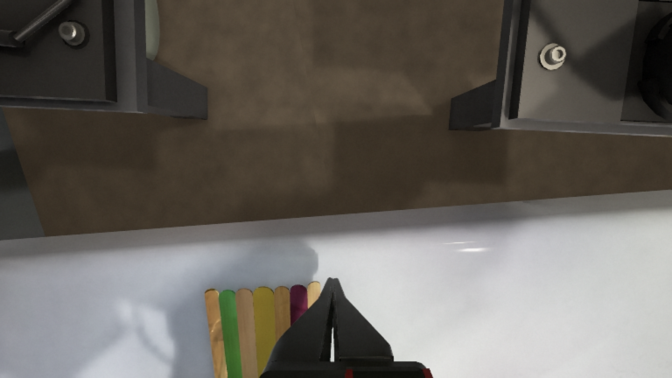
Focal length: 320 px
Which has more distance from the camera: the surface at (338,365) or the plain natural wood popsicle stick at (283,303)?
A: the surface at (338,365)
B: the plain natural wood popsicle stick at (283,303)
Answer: B
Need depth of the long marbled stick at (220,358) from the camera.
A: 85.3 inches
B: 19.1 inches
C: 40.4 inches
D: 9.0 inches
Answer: D
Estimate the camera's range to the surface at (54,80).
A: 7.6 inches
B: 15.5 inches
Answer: A
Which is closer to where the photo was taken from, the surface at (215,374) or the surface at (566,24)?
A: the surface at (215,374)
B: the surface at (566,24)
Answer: B
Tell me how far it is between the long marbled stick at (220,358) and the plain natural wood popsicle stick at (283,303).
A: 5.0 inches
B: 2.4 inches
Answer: B
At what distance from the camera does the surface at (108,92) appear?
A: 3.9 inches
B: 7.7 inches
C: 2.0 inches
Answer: B
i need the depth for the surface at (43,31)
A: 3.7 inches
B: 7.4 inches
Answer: B
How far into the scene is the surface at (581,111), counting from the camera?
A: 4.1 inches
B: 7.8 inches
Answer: B
